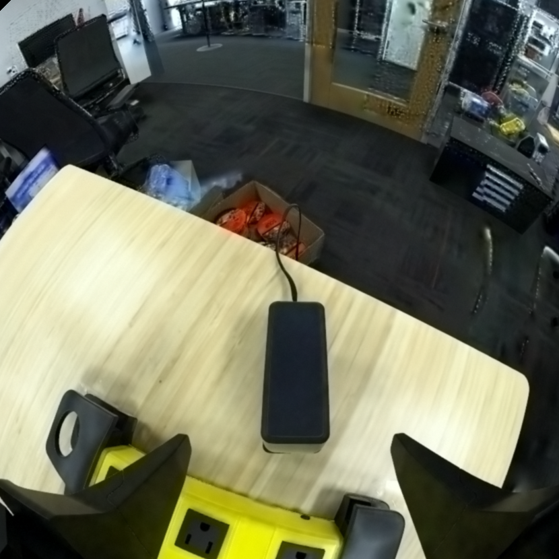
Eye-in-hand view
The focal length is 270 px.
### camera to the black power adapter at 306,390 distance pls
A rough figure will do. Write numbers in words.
Eleven centimetres

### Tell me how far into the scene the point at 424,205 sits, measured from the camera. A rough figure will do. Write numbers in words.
One hundred thirty-six centimetres

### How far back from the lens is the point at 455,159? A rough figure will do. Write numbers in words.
One hundred twenty-four centimetres

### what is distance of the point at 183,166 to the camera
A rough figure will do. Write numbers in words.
One hundred twenty-eight centimetres

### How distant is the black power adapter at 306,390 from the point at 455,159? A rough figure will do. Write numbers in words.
One hundred sixty-seven centimetres

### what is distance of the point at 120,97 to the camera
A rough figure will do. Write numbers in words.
Ninety-one centimetres

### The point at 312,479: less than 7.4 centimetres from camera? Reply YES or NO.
NO

